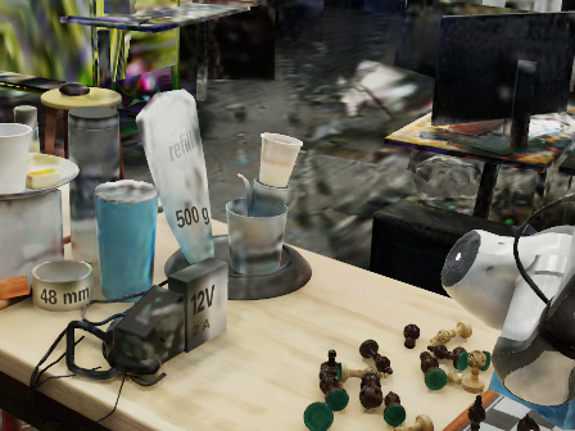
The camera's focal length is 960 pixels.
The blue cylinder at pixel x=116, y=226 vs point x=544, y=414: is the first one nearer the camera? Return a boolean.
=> false
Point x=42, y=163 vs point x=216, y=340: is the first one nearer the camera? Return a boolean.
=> false
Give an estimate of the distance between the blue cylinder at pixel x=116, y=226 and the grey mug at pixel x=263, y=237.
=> The Euclidean distance from the blue cylinder at pixel x=116, y=226 to the grey mug at pixel x=263, y=237 measures 0.23 m.
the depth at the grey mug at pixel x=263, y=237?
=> The grey mug at pixel x=263, y=237 sits 1.55 m from the camera.
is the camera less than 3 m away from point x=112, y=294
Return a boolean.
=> true
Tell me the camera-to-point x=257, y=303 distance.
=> Measured from the camera, point x=257, y=303 is 1.54 m away.
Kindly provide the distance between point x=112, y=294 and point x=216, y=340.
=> The straight-line distance between point x=112, y=294 and point x=216, y=340 is 0.21 m.
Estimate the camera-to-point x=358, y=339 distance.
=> Point x=358, y=339 is at a depth of 1.44 m.
